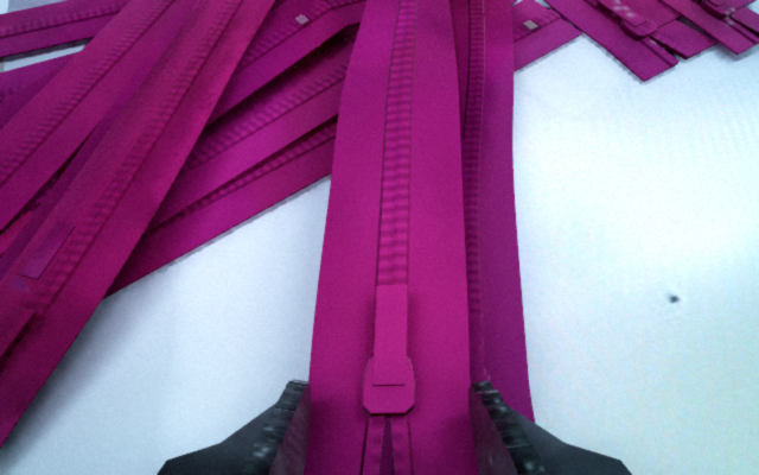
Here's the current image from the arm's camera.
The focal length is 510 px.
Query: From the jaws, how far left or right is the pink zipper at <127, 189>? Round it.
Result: 3 in left.
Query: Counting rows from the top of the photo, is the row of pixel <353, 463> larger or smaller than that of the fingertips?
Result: Larger.
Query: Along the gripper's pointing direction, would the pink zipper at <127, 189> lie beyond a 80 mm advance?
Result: no
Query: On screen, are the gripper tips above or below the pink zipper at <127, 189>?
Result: Below.
